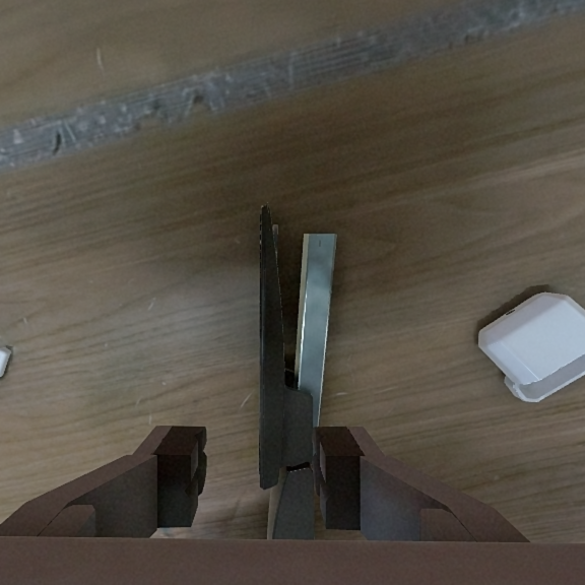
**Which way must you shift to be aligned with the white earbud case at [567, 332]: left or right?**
right

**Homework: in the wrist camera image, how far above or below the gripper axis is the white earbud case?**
2.7 cm up

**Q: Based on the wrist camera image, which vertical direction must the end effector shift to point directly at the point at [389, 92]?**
up

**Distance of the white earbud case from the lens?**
14.1 cm

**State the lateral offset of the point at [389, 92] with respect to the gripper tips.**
6.8 cm to the right

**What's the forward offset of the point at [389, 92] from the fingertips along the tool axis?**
5.8 cm

